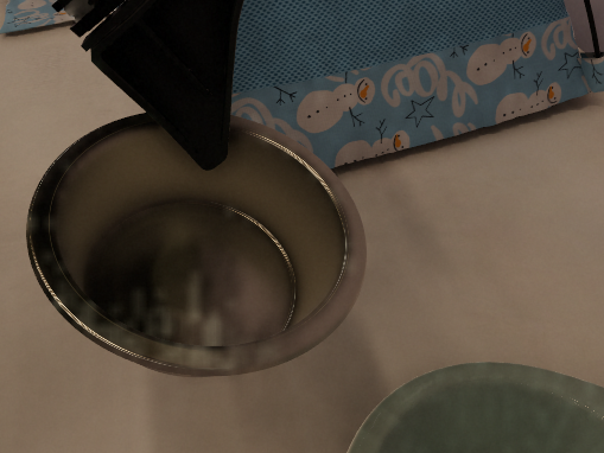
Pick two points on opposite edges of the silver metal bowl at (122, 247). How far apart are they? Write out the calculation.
Real size ≈ 12.9 cm
Opposite edges: (26, 241), (366, 250)
Apparent size = √((366 − 26)² + (250 − 241)²) = 340 px
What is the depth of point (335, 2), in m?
0.442
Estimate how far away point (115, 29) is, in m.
0.231
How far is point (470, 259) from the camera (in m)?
0.407
